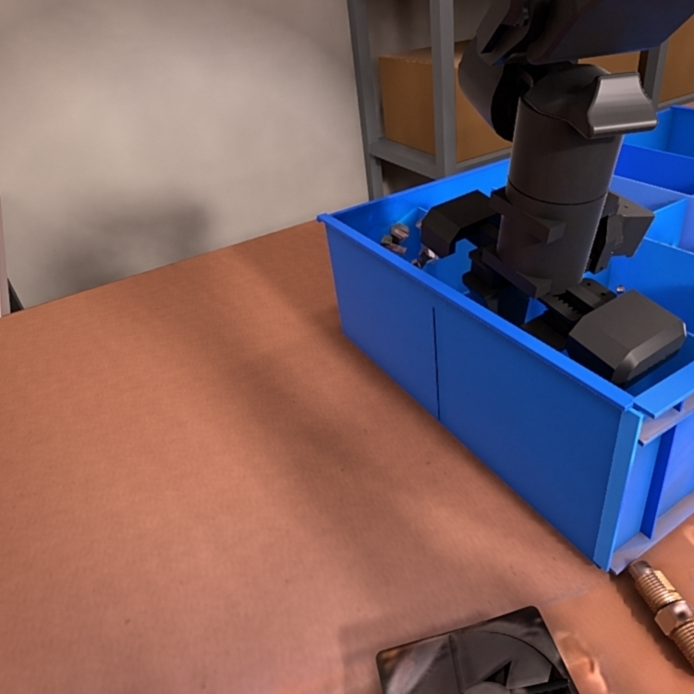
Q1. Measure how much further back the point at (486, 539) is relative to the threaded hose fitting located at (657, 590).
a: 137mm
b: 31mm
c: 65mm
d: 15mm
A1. c

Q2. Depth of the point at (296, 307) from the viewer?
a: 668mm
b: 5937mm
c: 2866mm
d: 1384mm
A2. a

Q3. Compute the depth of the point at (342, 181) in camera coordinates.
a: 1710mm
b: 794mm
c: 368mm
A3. a

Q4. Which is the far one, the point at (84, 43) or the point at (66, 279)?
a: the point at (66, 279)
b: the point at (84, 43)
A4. a

